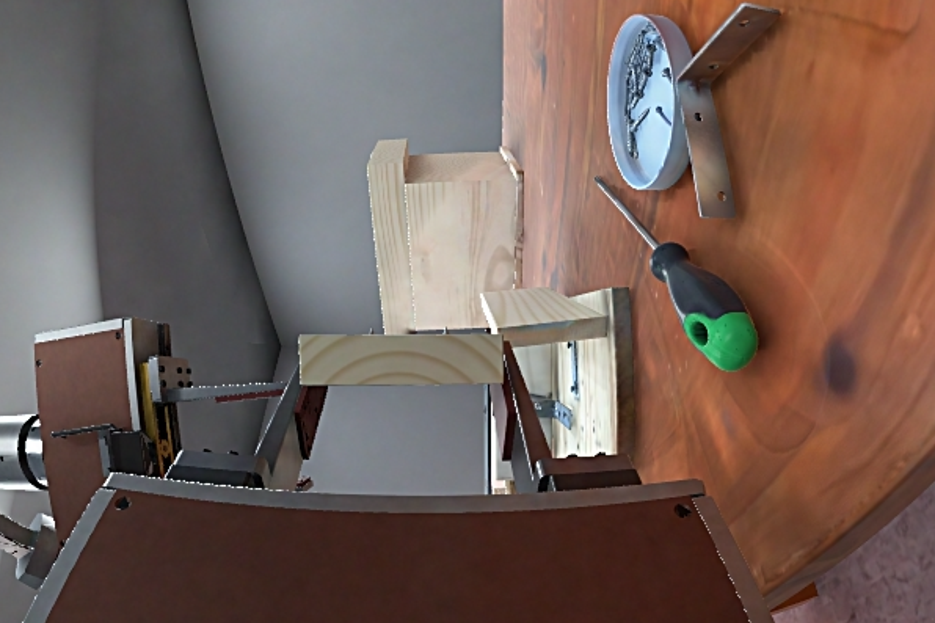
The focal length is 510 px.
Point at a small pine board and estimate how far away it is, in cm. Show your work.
Pixel: (325, 364)
Edges: (300, 360), (503, 360)
Span in the image = 503 - 300 = 203 px
True span ~ 6.2 cm
Depth = focal length * true span / span in the image = 510 * 6.2 / 203 = 15.6 cm
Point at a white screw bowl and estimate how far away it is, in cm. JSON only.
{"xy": [662, 148], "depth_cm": 24.5}
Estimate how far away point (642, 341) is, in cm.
30.0
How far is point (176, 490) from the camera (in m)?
0.11
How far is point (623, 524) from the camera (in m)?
0.10
